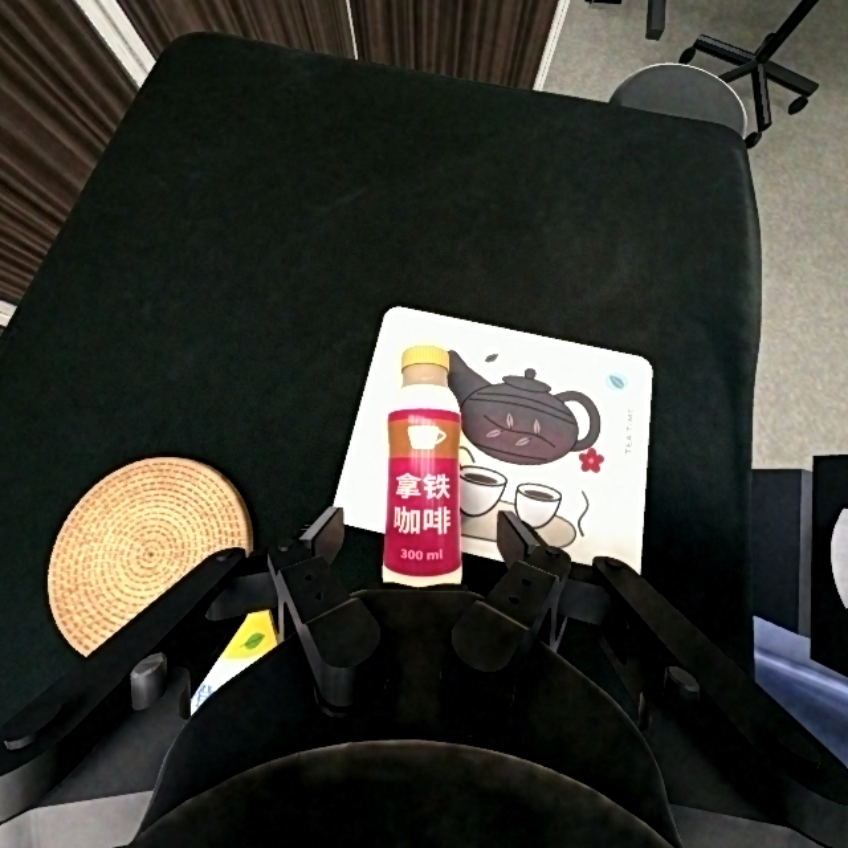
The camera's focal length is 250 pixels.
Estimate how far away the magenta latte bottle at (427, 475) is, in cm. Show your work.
Physical size ~ 5.1 cm
Opposite edges: (388, 475), (459, 475)
Size in pixels = 459 - 388 = 71 px
Distance = focal length * physical size / size in pixels = 250 * 5.1 / 71 = 18.0 cm
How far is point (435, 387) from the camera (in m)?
0.183
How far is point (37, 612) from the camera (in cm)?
20.3
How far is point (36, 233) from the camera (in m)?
0.489
